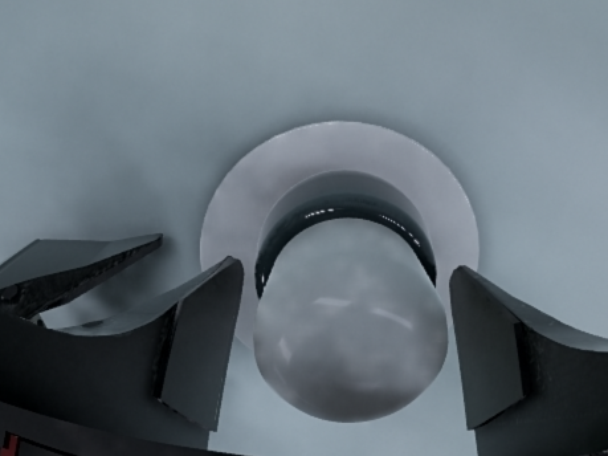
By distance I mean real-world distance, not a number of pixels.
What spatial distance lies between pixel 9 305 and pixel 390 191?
0.498 ft

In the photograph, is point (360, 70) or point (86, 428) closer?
point (86, 428)

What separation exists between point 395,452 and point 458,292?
170 mm

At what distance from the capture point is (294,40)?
0.480 feet

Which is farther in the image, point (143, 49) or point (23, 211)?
point (23, 211)

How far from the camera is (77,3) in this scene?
14.2cm

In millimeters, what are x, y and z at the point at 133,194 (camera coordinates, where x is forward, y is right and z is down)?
(174, -86, -19)

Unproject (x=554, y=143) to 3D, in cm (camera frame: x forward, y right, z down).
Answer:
(14.9, 11.9, -4.6)

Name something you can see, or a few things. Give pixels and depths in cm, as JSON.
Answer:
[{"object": "small dark pot", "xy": [386, 199], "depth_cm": 12.2}]

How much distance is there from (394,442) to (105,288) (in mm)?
216

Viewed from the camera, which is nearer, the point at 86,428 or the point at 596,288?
the point at 86,428

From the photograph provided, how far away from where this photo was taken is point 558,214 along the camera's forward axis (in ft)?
0.528

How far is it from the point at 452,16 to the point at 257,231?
0.434 feet

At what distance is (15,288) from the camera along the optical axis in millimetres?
114

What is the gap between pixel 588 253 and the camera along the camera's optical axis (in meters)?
0.166

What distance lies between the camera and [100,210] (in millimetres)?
178

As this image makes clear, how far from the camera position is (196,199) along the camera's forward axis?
17.3 centimetres

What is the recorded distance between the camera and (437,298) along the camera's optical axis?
3.57 inches
